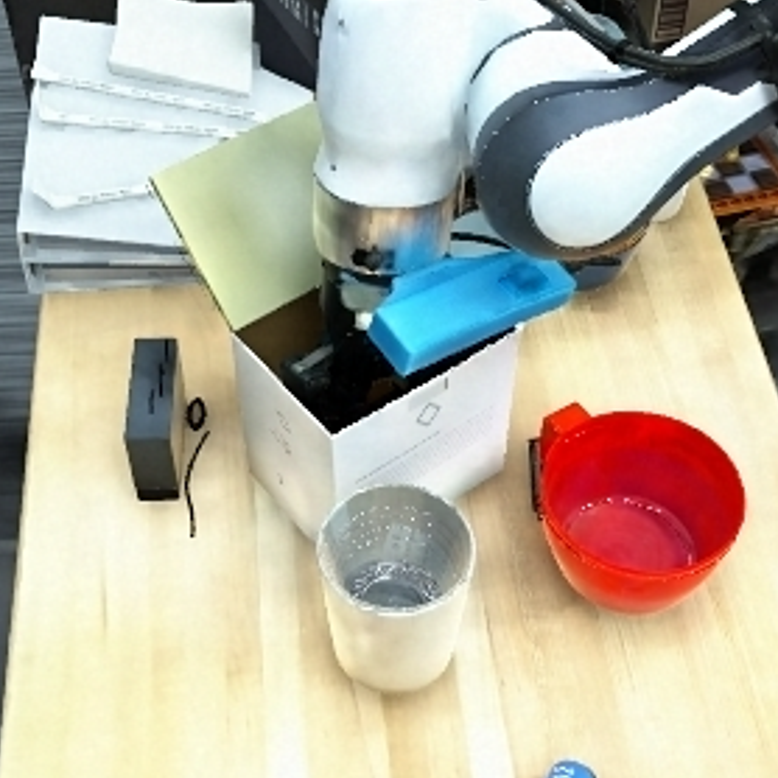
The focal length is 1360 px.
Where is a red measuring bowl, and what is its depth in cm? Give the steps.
Position in the image: (661, 496)
Edge pixels: (540, 498), (741, 528)
Span in pixels = sqrt((741 - 540)^2 + (528 - 498)^2) = 203 px
Physical span ≈ 13.7 cm
Depth = focal length * physical span / span in pixels = 1360 * 13.7 / 203 = 91.8 cm
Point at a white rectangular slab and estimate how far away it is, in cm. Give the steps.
Position in the image: (177, 40)
Edge pixels: (116, 28), (251, 50)
Span in pixels = sqrt((251 - 116)^2 + (50 - 28)^2) = 137 px
Physical span ≈ 12.6 cm
Depth = focal length * physical span / span in pixels = 1360 * 12.6 / 137 = 125.1 cm
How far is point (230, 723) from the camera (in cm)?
89.0
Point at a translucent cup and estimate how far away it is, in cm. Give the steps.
Position in the image: (390, 527)
Edge pixels: (319, 547), (472, 547)
Span in pixels = 472 - 319 = 153 px
Physical span ≈ 9.5 cm
Depth = focal length * physical span / span in pixels = 1360 * 9.5 / 153 = 84.4 cm
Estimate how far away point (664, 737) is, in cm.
88.8
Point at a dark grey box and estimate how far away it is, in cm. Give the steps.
Position in the image: (155, 451)
Edge pixels: (157, 500), (174, 338)
Span in pixels = sqrt((174 - 157)^2 + (500 - 338)^2) = 163 px
Physical span ≈ 12.0 cm
Depth = focal length * physical span / span in pixels = 1360 * 12.0 / 163 = 100.1 cm
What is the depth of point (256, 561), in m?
0.97
